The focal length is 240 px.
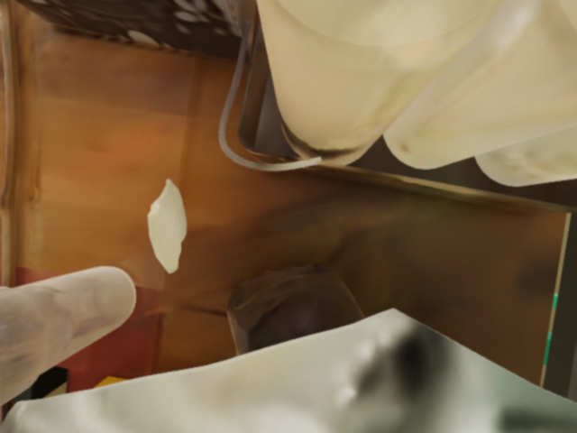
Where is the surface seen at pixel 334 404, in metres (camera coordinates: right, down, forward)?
(0.015, 0.061, 0.079)

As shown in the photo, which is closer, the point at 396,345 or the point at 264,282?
the point at 396,345

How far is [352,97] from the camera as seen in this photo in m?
0.110

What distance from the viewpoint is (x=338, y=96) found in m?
0.111

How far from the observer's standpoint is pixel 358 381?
78 mm

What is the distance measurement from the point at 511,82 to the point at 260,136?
7.90 inches

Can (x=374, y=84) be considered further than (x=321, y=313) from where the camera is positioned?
No

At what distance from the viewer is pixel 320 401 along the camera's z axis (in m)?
0.080

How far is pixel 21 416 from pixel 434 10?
0.219m

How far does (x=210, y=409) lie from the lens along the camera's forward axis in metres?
0.081

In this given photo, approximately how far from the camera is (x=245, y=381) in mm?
82

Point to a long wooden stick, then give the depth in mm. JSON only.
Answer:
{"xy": [12, 74], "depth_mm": 267}

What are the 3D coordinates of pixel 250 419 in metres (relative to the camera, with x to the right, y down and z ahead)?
(-0.013, 0.067, 0.081)

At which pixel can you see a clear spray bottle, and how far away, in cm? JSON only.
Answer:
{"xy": [89, 306], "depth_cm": 20.5}

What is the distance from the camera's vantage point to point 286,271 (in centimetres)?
24.6

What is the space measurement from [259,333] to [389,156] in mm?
208

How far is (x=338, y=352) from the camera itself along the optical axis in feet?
0.264

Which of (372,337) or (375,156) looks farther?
(375,156)

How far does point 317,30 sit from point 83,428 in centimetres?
16.7
